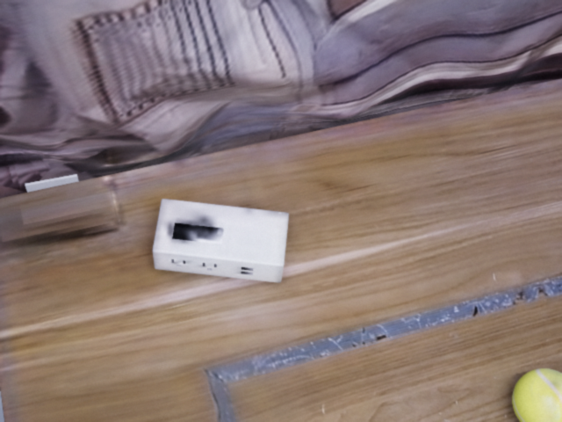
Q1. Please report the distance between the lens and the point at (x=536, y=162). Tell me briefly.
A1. 1130 mm.

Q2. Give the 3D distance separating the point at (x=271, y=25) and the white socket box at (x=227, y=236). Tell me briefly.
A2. Looks like 228 mm.

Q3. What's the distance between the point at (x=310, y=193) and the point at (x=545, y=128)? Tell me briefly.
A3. Somewhere around 316 mm.

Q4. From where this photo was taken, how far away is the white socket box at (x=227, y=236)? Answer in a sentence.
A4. The camera is 1000 mm from the white socket box at (x=227, y=236).

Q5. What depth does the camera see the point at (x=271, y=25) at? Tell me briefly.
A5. Approximately 957 mm.

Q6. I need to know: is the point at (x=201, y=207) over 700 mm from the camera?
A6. Yes.

